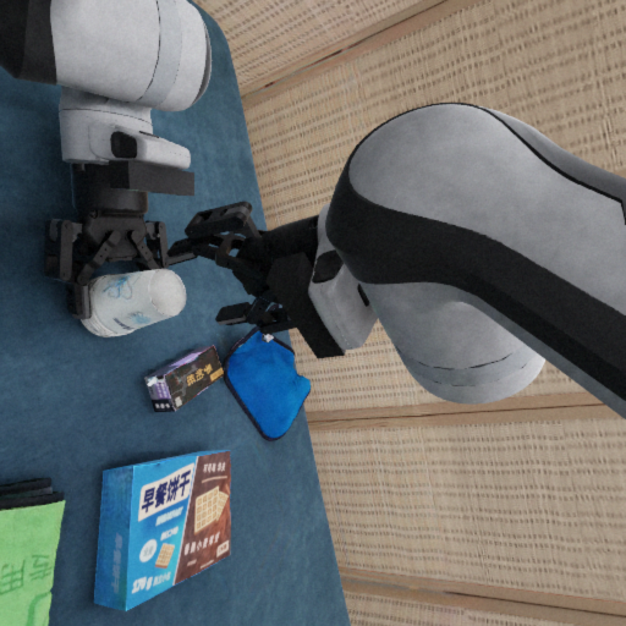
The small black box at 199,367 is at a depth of 556 millimetres.
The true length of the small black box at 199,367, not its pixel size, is 112 millimetres.
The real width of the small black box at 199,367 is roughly 57 millimetres.
